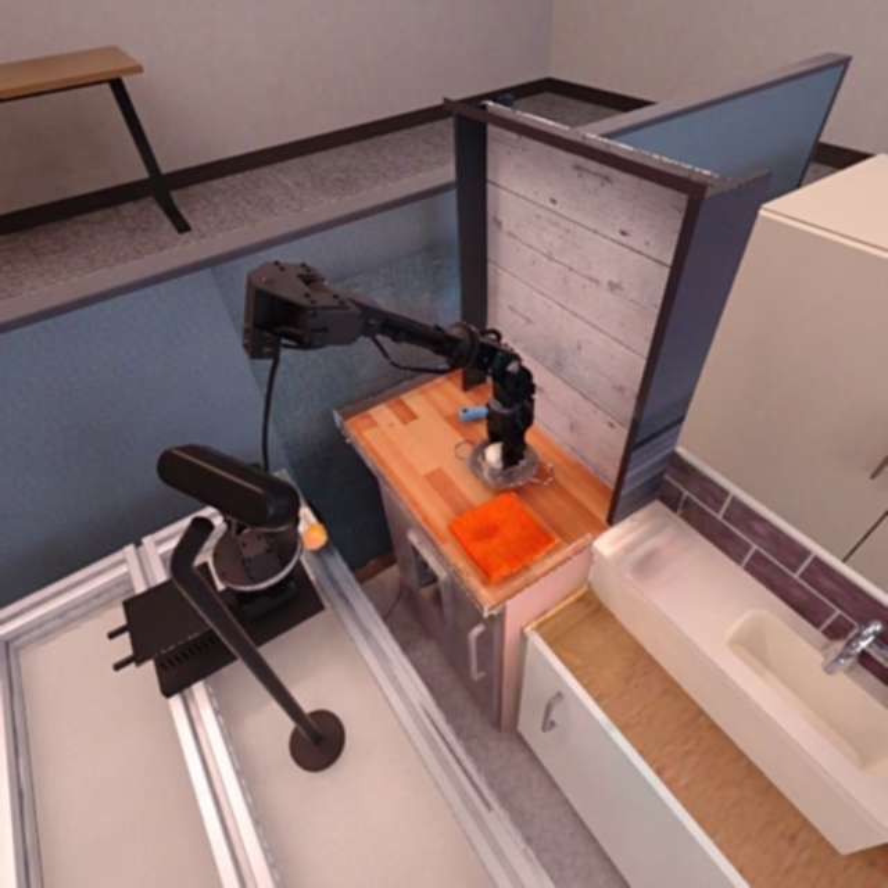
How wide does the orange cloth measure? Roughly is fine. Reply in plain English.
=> Maybe 0.10 meters.
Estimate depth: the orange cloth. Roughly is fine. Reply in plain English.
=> Looks like 0.69 meters.
